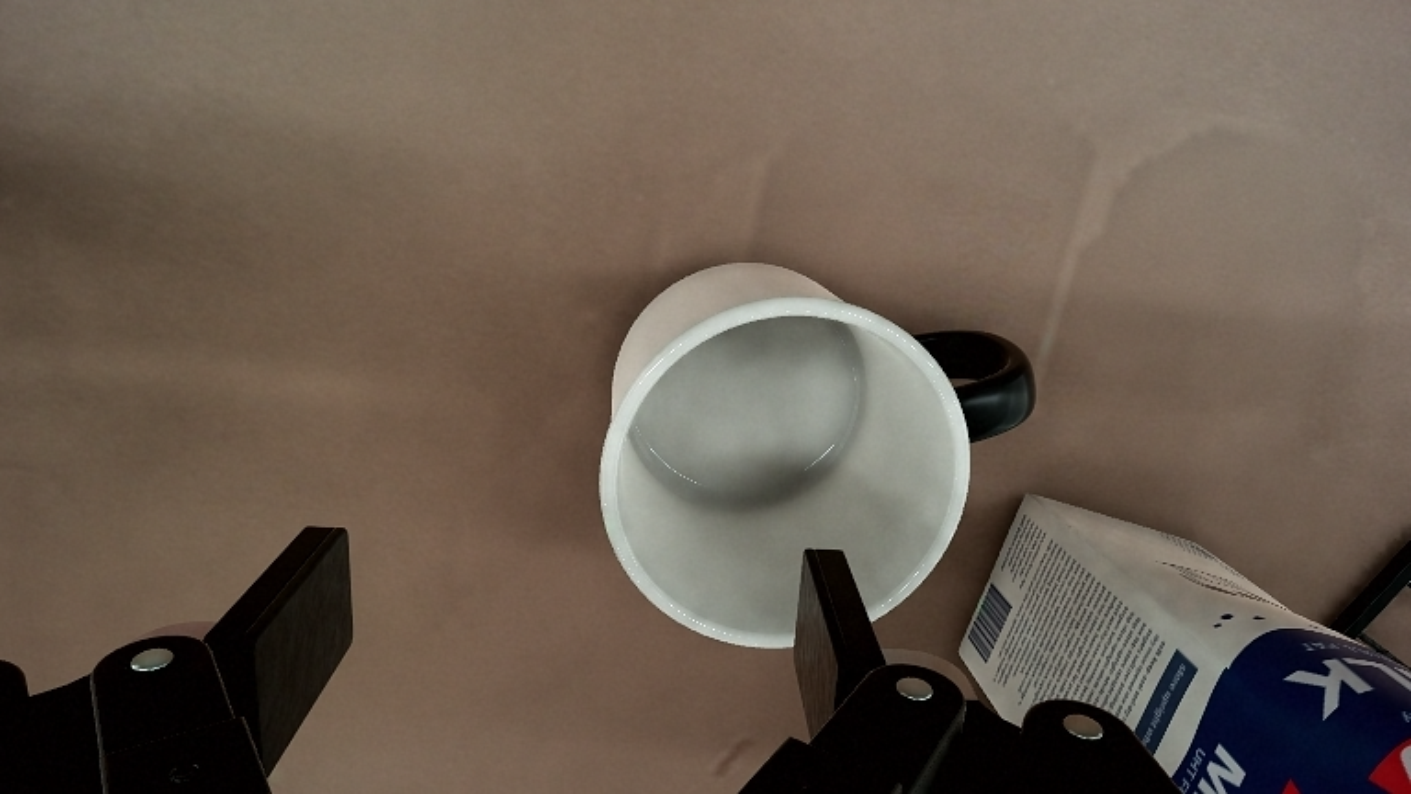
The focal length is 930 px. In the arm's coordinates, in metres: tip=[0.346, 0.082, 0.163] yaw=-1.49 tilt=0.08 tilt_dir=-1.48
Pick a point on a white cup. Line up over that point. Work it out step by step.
White cup: at (829, 451)
Going straight down, the gripper lands at: (592, 357)
Gap right in the picture ≈ 0.083 m
Gap up in the picture ≈ -0.029 m
Picture right, in the arm's axes = (cos(yaw), sin(yaw)) = (cos(-1.49), sin(-1.49)) = (0.081, -0.997)
Picture up, in the arm's axes = (-sin(yaw), cos(yaw)) = (0.997, 0.081)
Move = gap right × picture right + gap up × picture up = 0.083 × (0.081, -0.997) + (-0.029) × (0.997, 0.081) = (-0.022, -0.085) m
New position = tip + move = (0.346, 0.082) + (-0.022, -0.085) = (0.324, -0.003) m
Length of the move = √((-0.022)² + (-0.085)²) = 0.088 m
Lined up already (within 0.02 m)? 0.088 ≥ 0.02, so no
